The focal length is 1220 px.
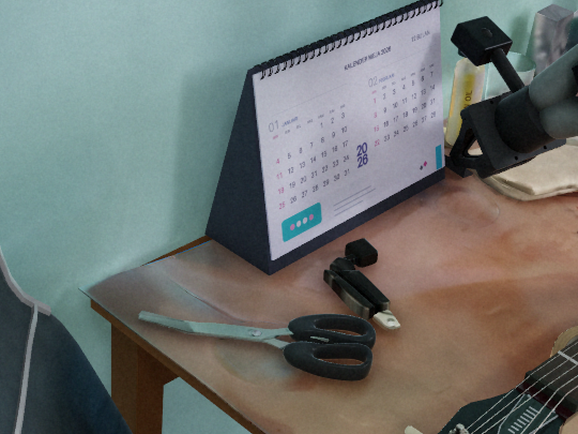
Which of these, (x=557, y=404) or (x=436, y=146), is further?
(x=436, y=146)

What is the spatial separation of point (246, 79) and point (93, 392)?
0.294m

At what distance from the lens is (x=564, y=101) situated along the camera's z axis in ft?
3.566

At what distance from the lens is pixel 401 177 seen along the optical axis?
1170mm

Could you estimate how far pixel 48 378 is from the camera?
0.787m

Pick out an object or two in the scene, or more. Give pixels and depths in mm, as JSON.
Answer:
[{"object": "desk calendar", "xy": [287, 159], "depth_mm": 1045}, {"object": "scissors", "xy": [333, 343], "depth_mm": 989}]

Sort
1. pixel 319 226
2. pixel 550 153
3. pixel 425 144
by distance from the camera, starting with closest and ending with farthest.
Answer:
pixel 319 226, pixel 425 144, pixel 550 153

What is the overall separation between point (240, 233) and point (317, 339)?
136mm

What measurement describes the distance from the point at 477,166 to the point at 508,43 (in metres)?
0.120

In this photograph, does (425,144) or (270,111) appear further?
(425,144)

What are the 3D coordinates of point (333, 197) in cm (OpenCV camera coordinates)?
(4.0, -1.7, 110.2)

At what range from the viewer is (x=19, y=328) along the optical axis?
76.0 cm

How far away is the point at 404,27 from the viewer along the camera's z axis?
44.03 inches

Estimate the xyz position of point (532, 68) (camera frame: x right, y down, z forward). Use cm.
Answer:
(26.9, -16.4, 134.7)

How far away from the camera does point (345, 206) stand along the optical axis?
1.117m

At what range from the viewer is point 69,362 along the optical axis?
0.822 m

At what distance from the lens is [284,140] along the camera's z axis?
3.401 ft
